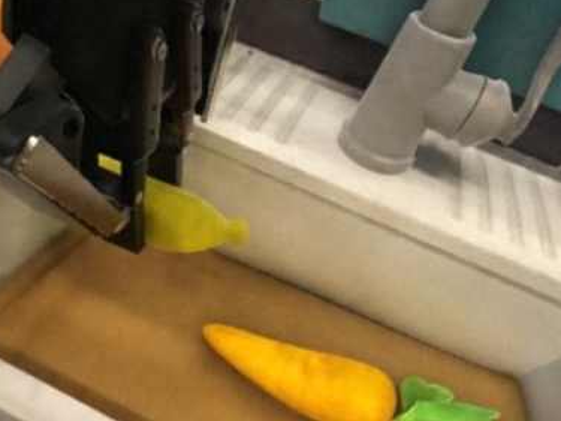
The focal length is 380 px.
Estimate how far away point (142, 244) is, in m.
0.182
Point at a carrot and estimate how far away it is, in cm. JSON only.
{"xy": [359, 405], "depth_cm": 18.2}
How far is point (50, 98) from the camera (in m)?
0.091
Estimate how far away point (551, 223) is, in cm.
22.9
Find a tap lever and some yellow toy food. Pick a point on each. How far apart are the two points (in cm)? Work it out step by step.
Tap lever: pixel (491, 107), depth ≈ 18.6 cm
Yellow toy food: pixel (172, 228), depth ≈ 17.8 cm
Offset across the image ≈ 16.7 cm
Depth offset = 18.6 - 17.8 = 0.8 cm
Straight-line distance = sqrt(offset across the image^2 + depth offset^2) = sqrt(16.7^2 + 0.8^2) = 16.7 cm
